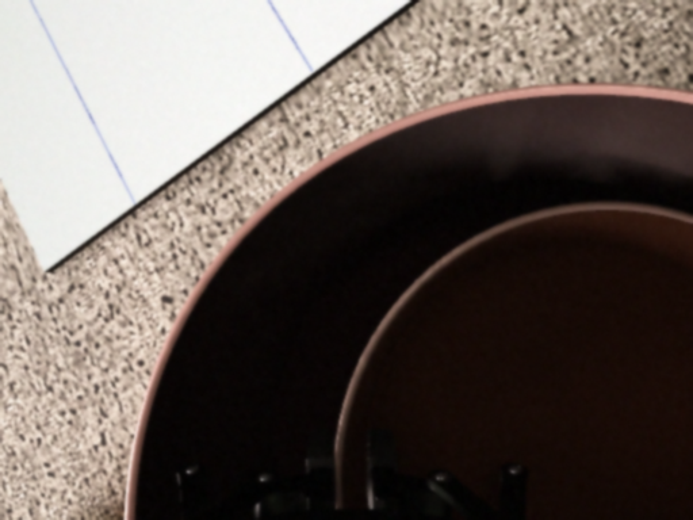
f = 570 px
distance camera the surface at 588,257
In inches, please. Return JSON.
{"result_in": 7.1}
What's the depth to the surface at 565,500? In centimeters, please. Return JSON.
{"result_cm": 18.1}
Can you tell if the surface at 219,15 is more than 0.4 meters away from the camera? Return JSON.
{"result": false}
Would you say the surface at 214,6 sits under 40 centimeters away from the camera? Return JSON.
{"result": true}
